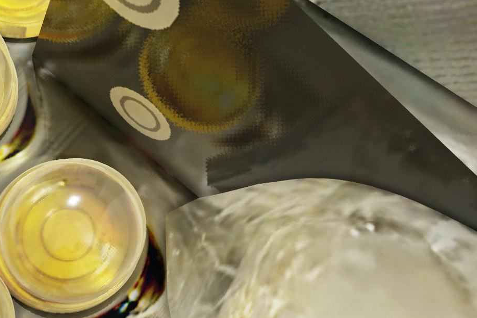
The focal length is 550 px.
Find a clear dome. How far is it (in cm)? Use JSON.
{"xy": [102, 252], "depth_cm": 21.4}
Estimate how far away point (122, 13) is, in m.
0.196
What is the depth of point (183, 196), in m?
0.285
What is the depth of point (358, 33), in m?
0.152
